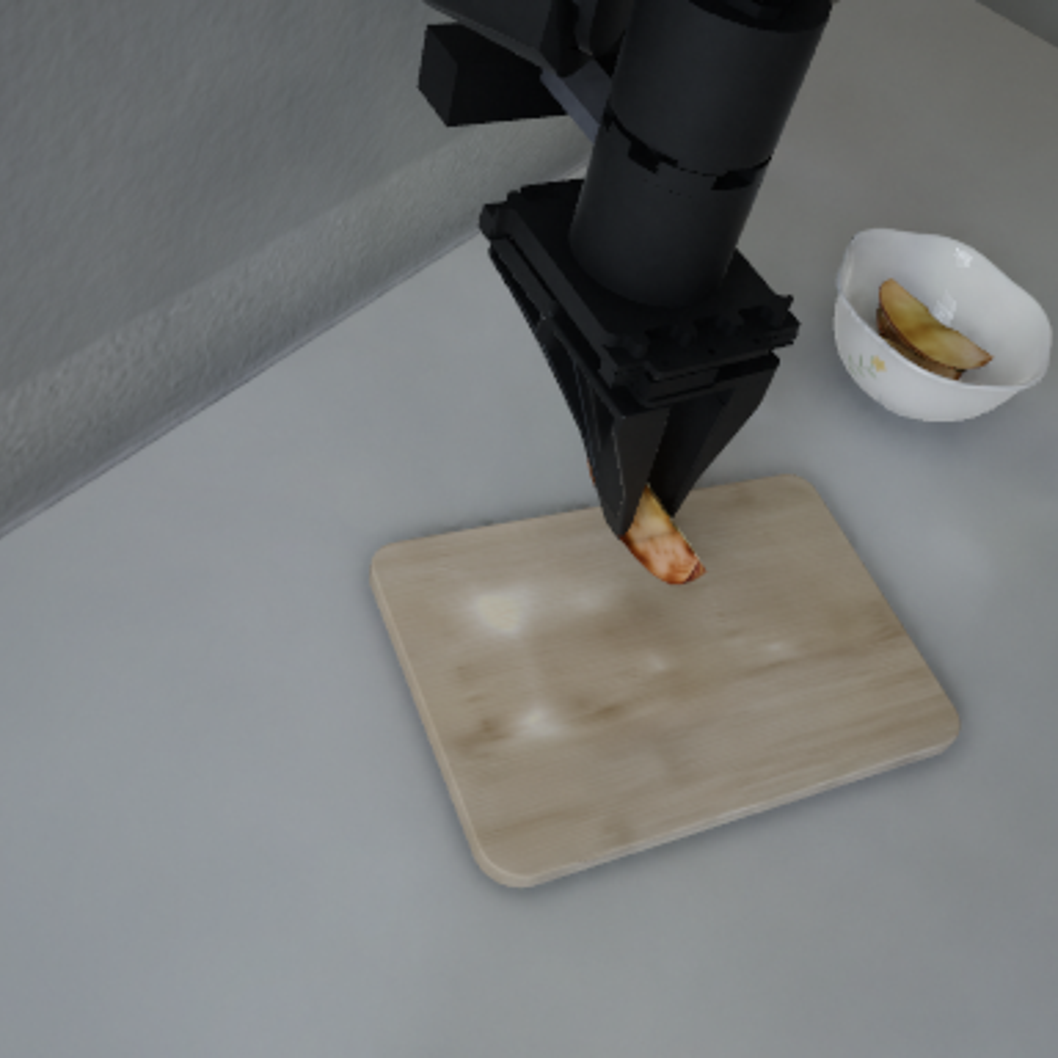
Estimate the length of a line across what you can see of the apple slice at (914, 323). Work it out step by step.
True size ≈ 6.3 cm
Opposite edges: (879, 296), (973, 368)
Size in the image = sqrt((973 - 879)^2 + (368 - 296)^2) = 118 px
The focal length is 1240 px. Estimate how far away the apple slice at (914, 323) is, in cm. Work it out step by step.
Depth = focal length * true size / size in the image = 1240 * 6.3 / 118 = 66.2 cm
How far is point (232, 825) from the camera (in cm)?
42.7
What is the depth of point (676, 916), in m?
0.451
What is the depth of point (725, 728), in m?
0.497
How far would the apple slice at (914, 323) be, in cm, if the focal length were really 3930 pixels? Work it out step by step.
Depth = focal length * true size / size in the image = 3930 * 6.3 / 118 = 209.8 cm
